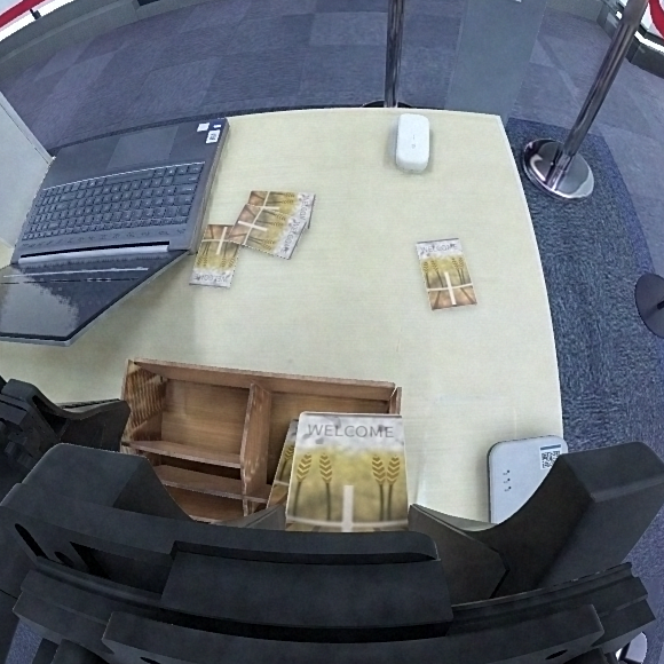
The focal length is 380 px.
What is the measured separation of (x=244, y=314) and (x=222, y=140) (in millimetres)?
275

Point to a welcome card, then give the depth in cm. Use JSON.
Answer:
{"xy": [444, 263], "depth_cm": 40.7}

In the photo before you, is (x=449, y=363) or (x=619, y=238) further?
(x=619, y=238)

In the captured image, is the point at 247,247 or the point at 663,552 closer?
the point at 247,247

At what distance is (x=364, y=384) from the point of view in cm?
22.9

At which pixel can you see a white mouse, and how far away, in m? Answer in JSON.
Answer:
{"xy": [409, 150], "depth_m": 0.431}

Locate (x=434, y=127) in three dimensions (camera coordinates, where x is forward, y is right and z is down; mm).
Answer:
(477, 146, -294)

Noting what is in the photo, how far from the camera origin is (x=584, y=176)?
1.279 m

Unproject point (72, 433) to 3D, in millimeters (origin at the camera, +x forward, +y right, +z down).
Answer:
(181, -152, 59)

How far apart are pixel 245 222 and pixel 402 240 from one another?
18.8cm

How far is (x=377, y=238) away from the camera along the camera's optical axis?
425 millimetres

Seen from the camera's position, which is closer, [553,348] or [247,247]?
[553,348]

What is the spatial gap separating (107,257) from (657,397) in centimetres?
163.0

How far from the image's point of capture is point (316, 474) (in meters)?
0.167

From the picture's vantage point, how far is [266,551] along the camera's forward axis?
0.114 feet

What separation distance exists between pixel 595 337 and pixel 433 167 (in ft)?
3.453

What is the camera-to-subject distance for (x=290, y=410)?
0.294m

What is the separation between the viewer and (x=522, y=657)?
0.072 ft

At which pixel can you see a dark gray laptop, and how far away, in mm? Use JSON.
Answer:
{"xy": [88, 192], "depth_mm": 474}

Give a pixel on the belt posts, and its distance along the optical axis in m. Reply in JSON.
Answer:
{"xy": [553, 159], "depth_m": 1.307}

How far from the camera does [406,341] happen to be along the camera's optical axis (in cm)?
38.6
